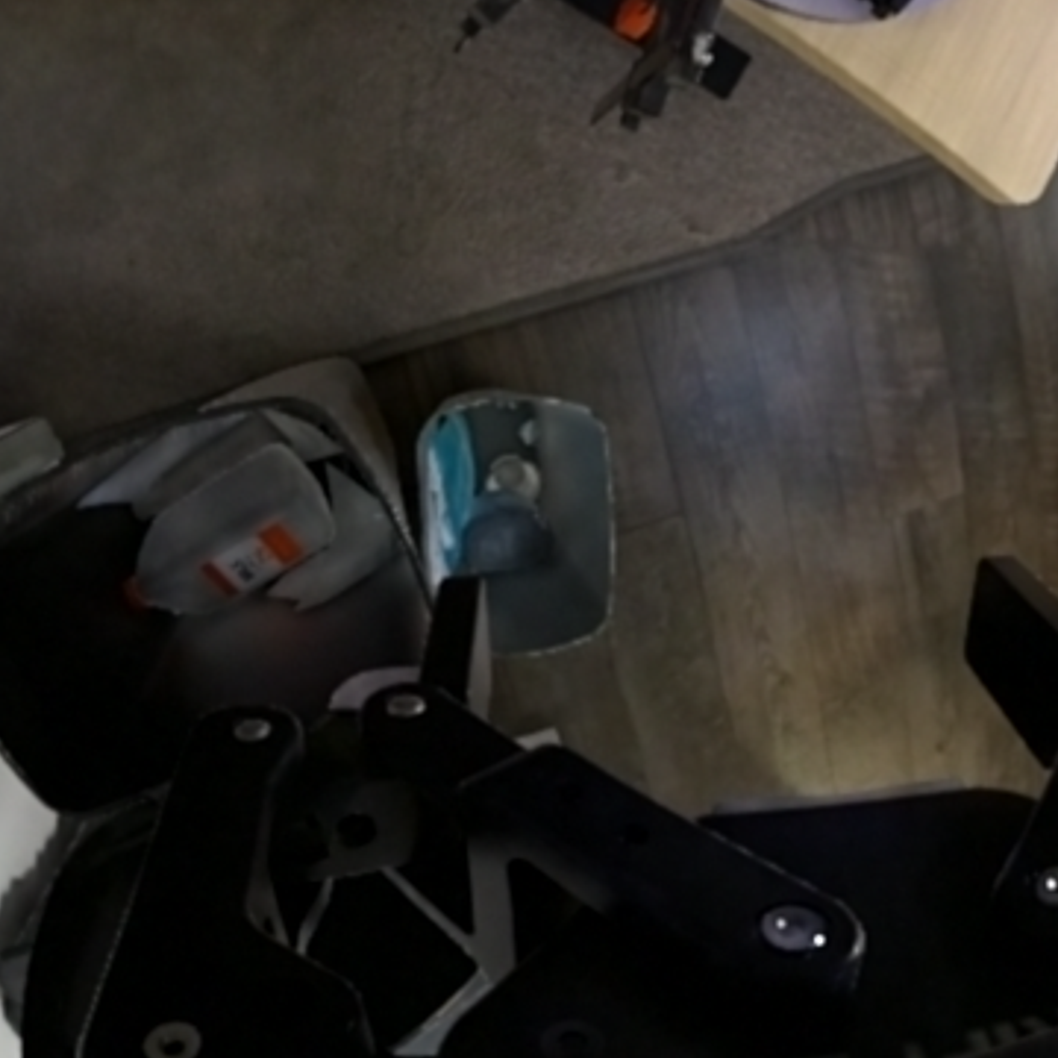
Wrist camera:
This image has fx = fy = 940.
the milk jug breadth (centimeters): 12.0
